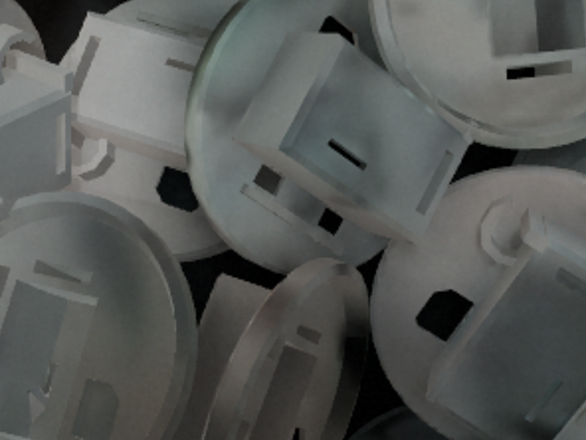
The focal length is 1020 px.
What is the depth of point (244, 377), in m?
0.09
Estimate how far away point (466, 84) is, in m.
0.11
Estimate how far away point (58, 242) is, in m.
0.11
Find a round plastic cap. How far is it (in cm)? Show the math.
Position in the image: (331, 88)
Edge pixels: (198, 204), (393, 78)
Apparent span = √((393 − 198)² + (204 − 78)²) = 232 px
Real span ≈ 2.3 cm
Distance = focal length × real span / apparent span = 1020 × 2.3 / 232 = 10.1 cm
